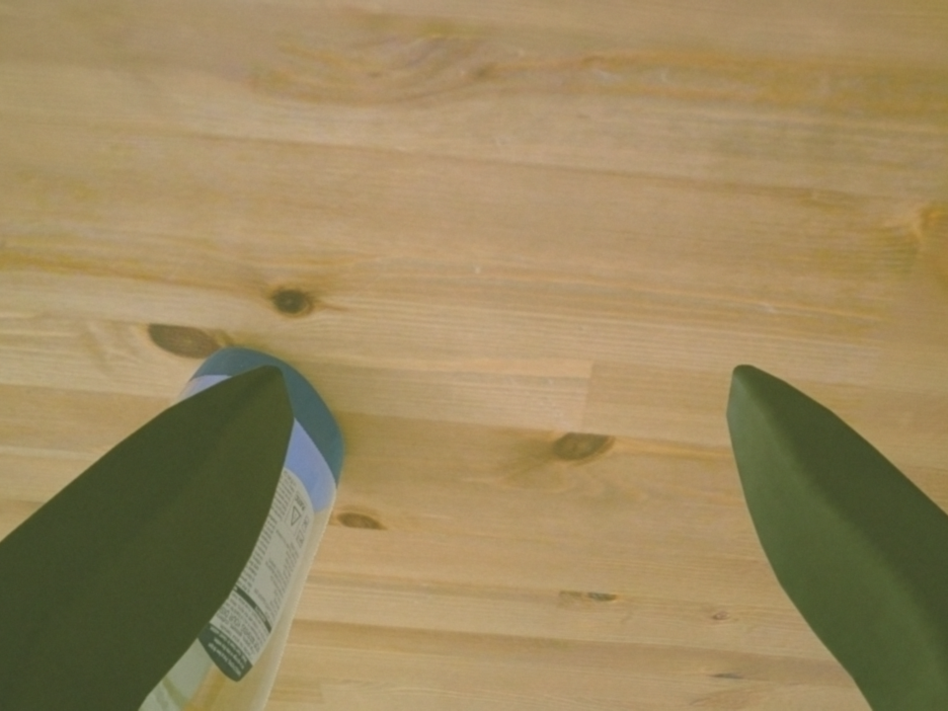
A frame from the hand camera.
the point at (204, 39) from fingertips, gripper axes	10.7 cm left, then 4.4 cm up, then 15.3 cm forward
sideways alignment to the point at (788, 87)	9.1 cm right
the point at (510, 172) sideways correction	0.5 cm left
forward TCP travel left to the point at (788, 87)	14.7 cm
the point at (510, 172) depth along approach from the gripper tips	15.5 cm
